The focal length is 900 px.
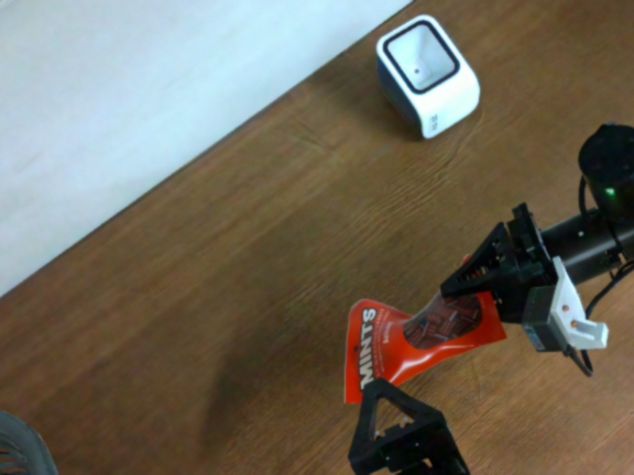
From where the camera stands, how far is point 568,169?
1.08 m

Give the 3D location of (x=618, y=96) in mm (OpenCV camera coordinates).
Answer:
(382, -179, 1123)

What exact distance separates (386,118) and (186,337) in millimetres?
375

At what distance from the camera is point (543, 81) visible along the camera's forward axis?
114.6 centimetres

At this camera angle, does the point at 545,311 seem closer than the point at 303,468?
Yes

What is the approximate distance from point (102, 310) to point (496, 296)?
48.0 cm

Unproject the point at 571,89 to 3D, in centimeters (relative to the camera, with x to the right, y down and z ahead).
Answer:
(32.6, -18.9, 113.6)

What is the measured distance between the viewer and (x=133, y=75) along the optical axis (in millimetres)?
976

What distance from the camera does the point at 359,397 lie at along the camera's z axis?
80.8cm

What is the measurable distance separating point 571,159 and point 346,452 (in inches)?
17.70

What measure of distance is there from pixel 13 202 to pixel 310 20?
41.6cm

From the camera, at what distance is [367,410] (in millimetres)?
618

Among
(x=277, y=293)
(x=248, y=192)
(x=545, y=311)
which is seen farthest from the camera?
(x=248, y=192)

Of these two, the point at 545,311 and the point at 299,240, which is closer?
the point at 545,311

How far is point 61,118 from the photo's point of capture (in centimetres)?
94.9

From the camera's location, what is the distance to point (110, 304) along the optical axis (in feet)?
3.49

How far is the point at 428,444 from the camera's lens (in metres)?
0.57
